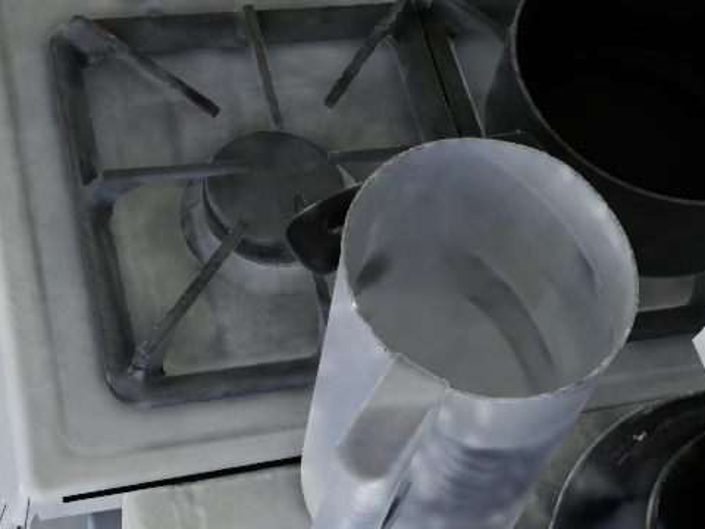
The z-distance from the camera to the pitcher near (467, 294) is 77.4cm.
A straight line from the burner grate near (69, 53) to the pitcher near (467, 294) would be 31.0cm long.
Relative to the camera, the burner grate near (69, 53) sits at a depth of 93.5cm.
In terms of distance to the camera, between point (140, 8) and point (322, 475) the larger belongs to point (140, 8).
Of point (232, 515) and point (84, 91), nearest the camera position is point (232, 515).
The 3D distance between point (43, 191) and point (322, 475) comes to 25.4cm.
